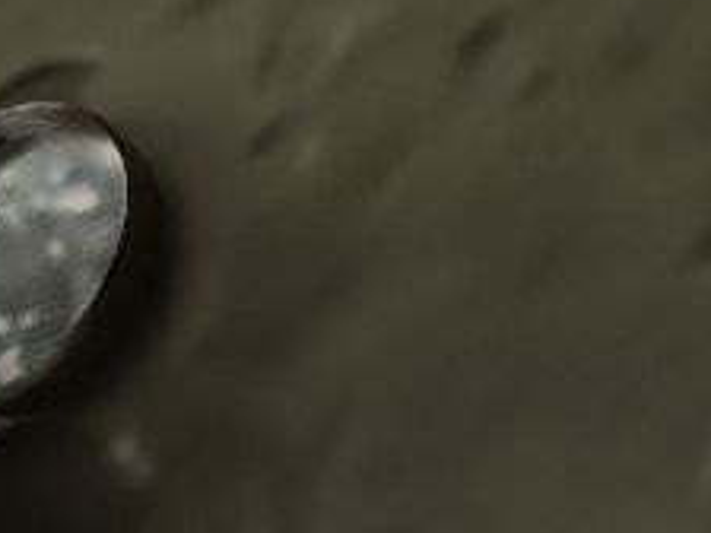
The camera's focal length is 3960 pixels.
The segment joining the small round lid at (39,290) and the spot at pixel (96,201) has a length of 1.1 in.
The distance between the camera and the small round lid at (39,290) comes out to 40.7 in.
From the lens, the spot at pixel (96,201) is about 40.9 in away.
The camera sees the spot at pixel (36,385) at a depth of 39.7 in.
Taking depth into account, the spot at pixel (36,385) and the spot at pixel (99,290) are 1.2 in apart.
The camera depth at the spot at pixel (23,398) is 39.8 in.
